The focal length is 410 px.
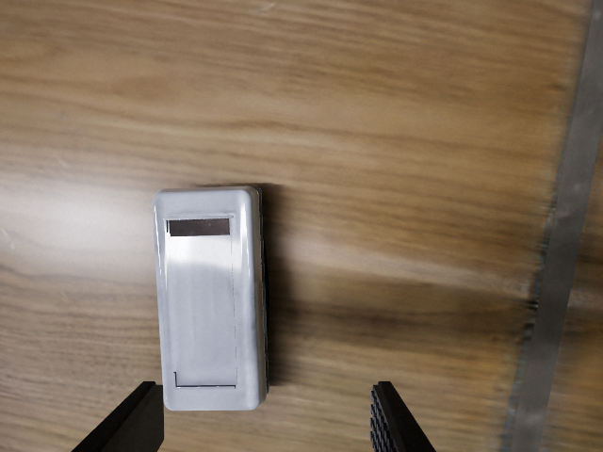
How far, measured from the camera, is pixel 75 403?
237mm

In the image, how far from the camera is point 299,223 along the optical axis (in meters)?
0.223

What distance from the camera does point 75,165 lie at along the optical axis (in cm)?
22.6

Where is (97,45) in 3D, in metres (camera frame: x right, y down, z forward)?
(-0.109, -0.096, 0.220)

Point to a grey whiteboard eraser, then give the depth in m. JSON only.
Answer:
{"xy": [190, 221], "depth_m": 0.196}

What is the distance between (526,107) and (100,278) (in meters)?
0.247

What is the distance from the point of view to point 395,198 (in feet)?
0.723

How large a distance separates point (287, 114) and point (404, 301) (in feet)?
0.390

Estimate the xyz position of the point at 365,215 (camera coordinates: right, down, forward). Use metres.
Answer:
(0.034, -0.006, 0.222)

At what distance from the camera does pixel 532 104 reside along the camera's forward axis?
0.213 m

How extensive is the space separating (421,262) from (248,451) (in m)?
0.145

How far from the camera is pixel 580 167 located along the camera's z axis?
0.705 ft

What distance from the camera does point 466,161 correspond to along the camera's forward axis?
21.7 centimetres

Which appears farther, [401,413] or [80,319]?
[80,319]

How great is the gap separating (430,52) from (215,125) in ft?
0.389

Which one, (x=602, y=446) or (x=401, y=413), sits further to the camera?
(x=602, y=446)

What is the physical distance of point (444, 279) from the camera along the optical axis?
223 millimetres
